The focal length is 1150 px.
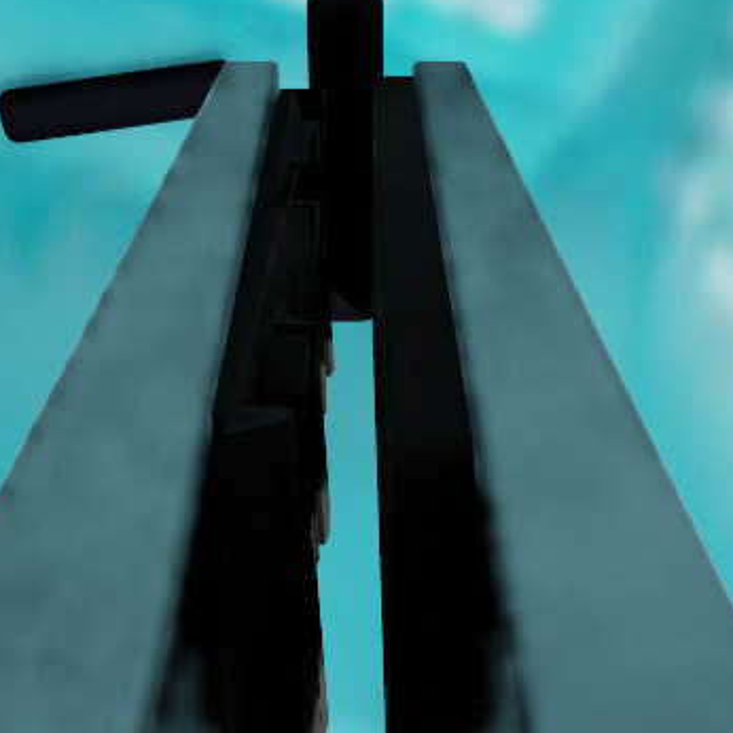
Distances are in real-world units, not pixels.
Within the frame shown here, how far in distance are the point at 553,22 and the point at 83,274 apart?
0.058 m

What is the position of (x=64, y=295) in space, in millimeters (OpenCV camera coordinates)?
(-31, -7, 120)

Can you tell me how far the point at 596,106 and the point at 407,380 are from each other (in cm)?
9.4

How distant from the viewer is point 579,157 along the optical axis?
133 mm

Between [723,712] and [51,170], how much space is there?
11.5cm

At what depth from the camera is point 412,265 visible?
0.055 meters

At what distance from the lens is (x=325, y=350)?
0.080 meters

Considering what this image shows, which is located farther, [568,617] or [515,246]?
[515,246]

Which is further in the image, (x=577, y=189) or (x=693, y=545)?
(x=577, y=189)

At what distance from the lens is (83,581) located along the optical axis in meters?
0.035

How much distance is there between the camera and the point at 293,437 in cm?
4.5

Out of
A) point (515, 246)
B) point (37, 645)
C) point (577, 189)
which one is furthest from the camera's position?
point (577, 189)

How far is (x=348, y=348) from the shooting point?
0.128 meters

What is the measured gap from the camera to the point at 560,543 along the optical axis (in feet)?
0.119

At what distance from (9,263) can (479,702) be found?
0.092m

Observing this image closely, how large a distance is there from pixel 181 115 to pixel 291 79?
0.51 inches

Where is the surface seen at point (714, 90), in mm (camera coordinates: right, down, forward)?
(37, -30, 122)

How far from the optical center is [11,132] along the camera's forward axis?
0.128 meters

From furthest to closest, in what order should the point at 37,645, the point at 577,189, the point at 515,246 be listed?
1. the point at 577,189
2. the point at 515,246
3. the point at 37,645

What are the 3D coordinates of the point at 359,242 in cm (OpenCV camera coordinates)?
(-0.1, -0.9, 8.5)

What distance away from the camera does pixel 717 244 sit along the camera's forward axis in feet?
0.382
